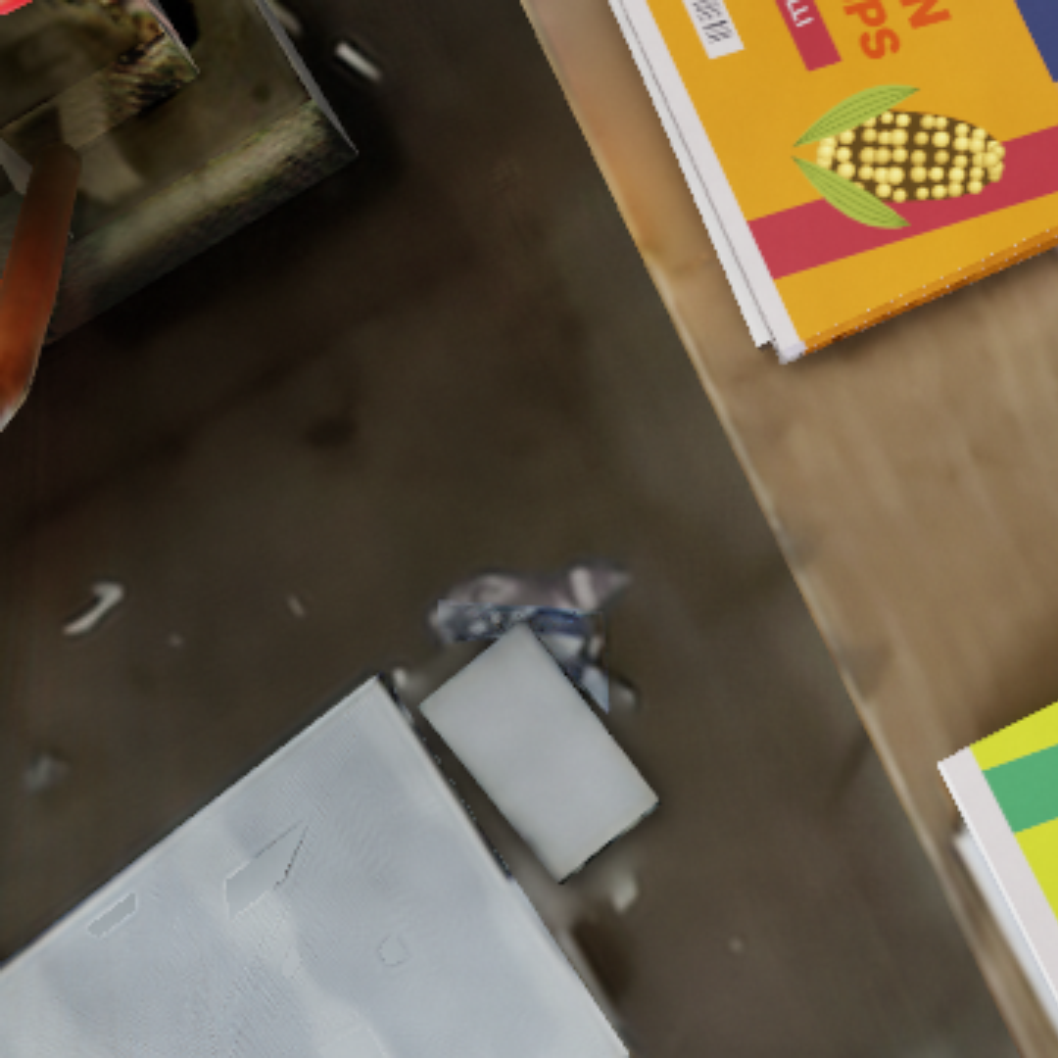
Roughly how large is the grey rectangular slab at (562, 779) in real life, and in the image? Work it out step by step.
Real span ≈ 15.3 cm
Opposite edges: (470, 662), (613, 843)
Apparent span = √((613 − 470)² + (843 − 662)²) = 231 px
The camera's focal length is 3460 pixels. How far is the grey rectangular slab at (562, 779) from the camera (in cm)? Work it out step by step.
Depth = focal length × real span / apparent span = 3460 × 15.3 / 231 = 229.2 cm
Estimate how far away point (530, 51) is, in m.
2.364
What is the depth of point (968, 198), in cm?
155.4
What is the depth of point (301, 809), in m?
2.260
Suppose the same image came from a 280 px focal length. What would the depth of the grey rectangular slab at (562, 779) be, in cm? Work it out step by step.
Depth = focal length × real span / apparent span = 280 × 15.3 / 231 = 18.5 cm
